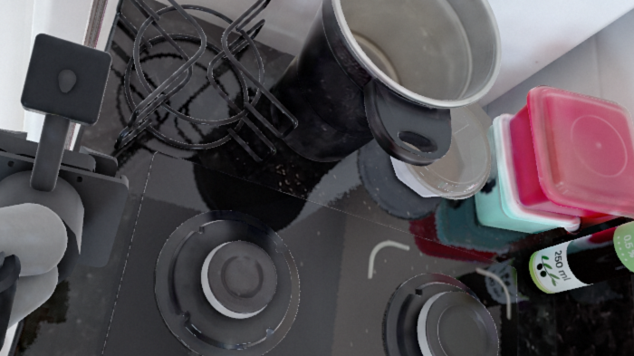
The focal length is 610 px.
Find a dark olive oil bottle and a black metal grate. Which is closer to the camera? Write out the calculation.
Dark olive oil bottle: at (602, 249), depth: about 63.3 cm
Black metal grate: at (134, 120), depth: about 52.2 cm
Compare the depths: 52.2 < 63.3
Closer to the camera: black metal grate
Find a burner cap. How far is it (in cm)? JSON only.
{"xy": [465, 325], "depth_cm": 62.7}
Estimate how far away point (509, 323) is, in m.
0.693
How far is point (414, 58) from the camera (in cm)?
62.4
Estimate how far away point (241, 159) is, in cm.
63.1
